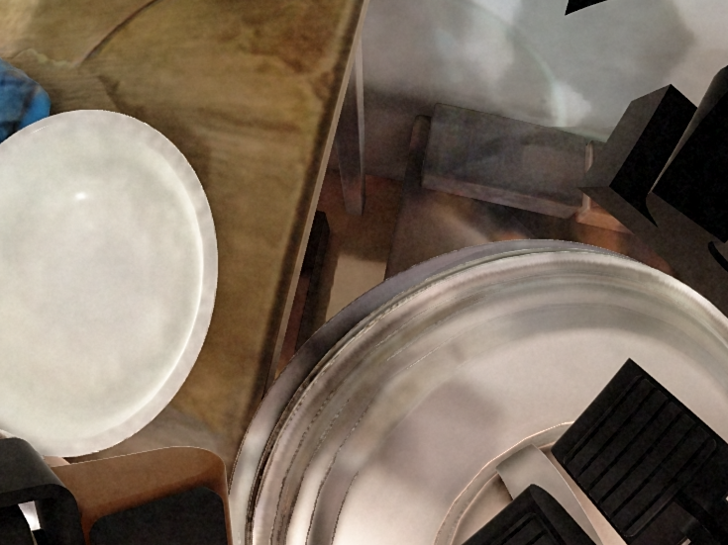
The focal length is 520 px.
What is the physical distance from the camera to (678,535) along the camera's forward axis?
6.9cm

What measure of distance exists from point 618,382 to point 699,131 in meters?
0.081

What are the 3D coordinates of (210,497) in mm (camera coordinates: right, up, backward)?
(-22, -33, -69)

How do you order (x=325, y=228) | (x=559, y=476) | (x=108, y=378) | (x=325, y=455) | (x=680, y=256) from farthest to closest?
(x=325, y=228) > (x=108, y=378) > (x=325, y=455) > (x=559, y=476) > (x=680, y=256)

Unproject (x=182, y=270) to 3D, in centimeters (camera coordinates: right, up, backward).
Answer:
(-9.1, 0.0, -25.0)

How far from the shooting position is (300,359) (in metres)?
0.256

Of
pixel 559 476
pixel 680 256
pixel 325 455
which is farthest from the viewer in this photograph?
pixel 325 455

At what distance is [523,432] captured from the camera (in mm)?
207

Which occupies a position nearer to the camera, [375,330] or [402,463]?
[402,463]

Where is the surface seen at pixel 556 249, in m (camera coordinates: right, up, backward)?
(0.099, 0.011, -0.254)

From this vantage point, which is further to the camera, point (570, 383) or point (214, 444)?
point (214, 444)

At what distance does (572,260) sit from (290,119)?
17.3 centimetres

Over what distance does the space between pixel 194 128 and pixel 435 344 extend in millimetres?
187

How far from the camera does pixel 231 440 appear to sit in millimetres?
252

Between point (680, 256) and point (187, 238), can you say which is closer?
point (680, 256)

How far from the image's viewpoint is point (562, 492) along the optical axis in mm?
192

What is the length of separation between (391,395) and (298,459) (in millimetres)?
52

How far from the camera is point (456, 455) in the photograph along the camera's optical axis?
0.207 m

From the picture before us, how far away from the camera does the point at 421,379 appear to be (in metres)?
0.219

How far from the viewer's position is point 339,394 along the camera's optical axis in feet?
0.751

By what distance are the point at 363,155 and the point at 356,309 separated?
57.0 cm

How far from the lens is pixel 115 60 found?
299 mm

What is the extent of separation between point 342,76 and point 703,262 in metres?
0.300
